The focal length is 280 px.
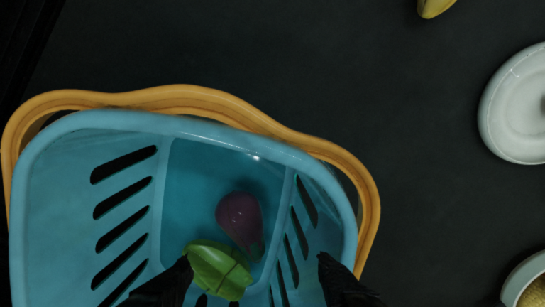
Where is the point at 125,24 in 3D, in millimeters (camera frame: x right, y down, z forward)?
(-124, -109, 237)

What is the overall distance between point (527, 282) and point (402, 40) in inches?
9.97

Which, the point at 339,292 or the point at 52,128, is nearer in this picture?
the point at 339,292

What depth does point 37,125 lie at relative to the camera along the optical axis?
14.3cm

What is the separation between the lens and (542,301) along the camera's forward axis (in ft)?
0.85

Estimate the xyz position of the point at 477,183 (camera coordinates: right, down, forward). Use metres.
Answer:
(0.197, 0.029, 0.269)

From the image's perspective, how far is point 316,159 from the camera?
0.443 ft

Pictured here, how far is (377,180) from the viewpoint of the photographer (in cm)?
27.1

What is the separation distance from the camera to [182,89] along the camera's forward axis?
0.423ft

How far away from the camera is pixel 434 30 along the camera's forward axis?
231 millimetres

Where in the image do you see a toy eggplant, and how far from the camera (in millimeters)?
(243,210), 238 millimeters

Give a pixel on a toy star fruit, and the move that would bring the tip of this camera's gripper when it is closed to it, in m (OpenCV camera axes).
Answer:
(202, 261), offset (-0.057, 0.053, 0.135)

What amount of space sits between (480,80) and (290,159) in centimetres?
21.3

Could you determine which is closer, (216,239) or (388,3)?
(388,3)

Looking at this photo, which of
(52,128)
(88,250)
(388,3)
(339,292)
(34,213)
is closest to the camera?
(339,292)

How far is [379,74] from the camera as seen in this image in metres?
0.24

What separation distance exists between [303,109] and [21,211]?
0.20 metres

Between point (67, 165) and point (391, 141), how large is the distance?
0.815 ft

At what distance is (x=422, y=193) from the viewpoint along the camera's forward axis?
0.27 m
